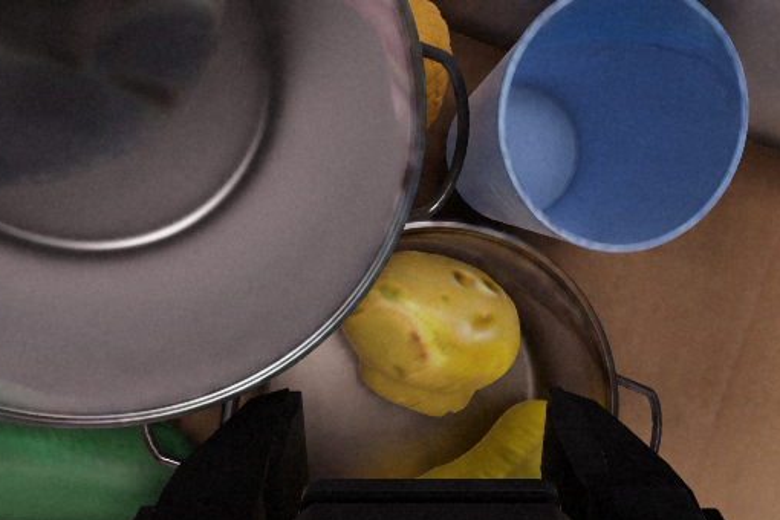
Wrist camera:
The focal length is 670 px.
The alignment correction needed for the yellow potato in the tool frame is 0.3 centimeters to the left and 0.8 centimeters up.
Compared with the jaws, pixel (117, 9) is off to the left.
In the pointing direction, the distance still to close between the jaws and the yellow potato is 2.0 centimeters.
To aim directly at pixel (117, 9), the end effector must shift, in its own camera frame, up.
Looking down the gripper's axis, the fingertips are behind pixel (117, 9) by 4.0 centimeters.
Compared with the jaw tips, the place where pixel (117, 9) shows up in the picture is higher.
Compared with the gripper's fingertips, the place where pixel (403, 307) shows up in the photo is higher.
